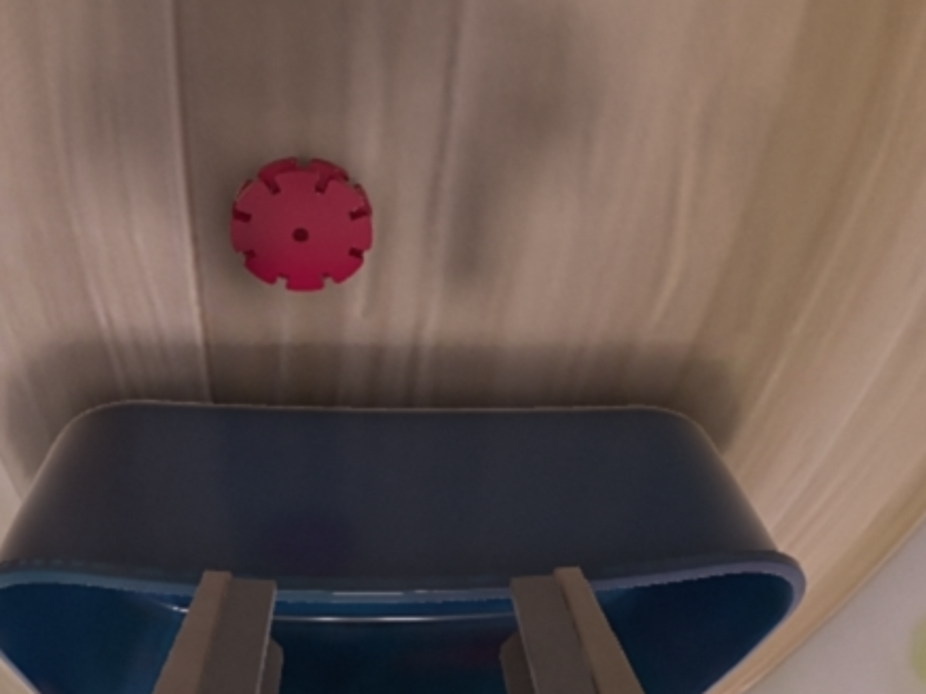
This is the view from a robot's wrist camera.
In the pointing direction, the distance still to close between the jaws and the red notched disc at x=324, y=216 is 61 millimetres.
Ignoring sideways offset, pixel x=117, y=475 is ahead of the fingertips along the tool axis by 52 millimetres.
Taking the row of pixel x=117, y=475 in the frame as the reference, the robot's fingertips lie below it.
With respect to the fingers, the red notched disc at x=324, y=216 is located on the left.
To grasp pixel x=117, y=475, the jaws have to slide left.
